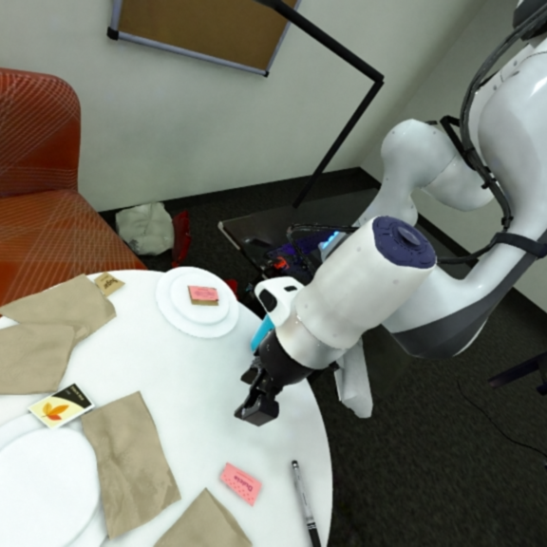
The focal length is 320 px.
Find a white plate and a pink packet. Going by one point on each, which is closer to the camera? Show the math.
White plate: pixel (209, 324), depth ~ 65.4 cm
Pink packet: pixel (235, 479), depth ~ 48.5 cm
Depths: 48.5 < 65.4
Closer: pink packet
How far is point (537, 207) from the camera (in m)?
0.329
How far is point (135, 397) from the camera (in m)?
0.505
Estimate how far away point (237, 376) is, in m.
0.612
